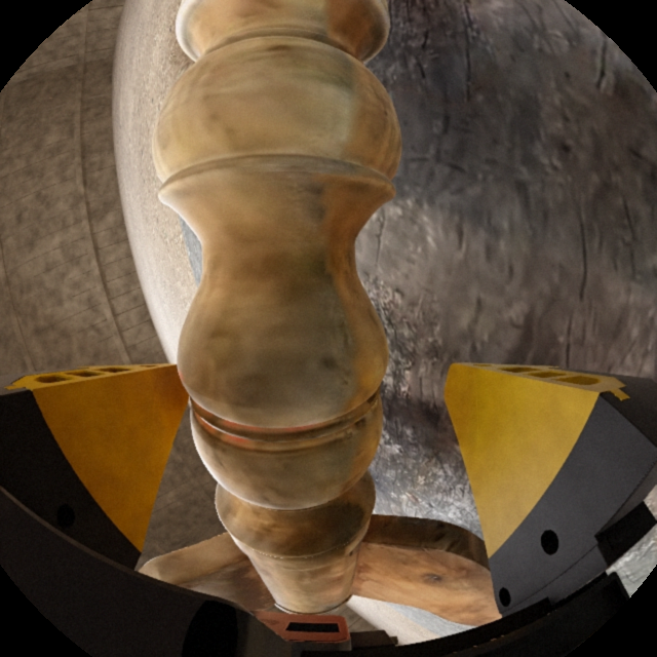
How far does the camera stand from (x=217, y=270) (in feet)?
0.229

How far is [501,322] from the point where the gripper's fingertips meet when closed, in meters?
0.097

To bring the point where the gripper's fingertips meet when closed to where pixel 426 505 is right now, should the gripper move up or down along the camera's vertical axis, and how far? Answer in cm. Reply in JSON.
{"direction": "down", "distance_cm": 15.0}

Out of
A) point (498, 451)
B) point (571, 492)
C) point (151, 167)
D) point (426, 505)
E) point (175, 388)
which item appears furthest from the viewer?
point (151, 167)

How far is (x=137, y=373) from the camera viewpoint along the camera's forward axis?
0.065 metres

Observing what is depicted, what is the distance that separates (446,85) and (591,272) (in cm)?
10.6

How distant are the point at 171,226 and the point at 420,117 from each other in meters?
0.769

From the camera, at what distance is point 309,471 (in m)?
0.073

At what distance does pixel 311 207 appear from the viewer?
0.060 meters

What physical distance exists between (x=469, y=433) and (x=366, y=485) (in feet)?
0.228

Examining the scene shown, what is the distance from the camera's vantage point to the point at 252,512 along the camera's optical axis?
96 millimetres

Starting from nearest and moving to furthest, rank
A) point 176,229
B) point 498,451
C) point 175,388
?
1. point 498,451
2. point 175,388
3. point 176,229

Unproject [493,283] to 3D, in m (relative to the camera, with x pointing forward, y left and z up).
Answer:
(0.116, -0.079, 0.021)

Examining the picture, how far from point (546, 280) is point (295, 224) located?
0.357ft

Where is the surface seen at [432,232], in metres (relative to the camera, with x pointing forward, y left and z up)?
(0.130, -0.053, 0.049)

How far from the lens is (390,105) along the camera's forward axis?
0.185 ft

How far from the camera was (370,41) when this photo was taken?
6.2 cm

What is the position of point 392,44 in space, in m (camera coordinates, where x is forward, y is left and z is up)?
(0.090, -0.034, 0.151)

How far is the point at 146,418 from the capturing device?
6.7 cm

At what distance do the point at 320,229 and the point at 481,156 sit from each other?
0.092m

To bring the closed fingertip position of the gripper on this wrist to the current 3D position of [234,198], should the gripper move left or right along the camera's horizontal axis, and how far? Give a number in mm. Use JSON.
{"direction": "left", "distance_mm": 16}

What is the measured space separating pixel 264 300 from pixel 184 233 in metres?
0.492

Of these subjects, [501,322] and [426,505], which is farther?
[426,505]

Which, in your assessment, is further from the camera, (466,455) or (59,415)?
(466,455)

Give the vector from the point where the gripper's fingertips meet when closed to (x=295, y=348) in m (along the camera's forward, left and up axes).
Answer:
(-0.028, 0.003, 0.015)

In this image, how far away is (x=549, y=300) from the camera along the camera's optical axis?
0.097 meters

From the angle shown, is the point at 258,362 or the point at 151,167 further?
the point at 151,167
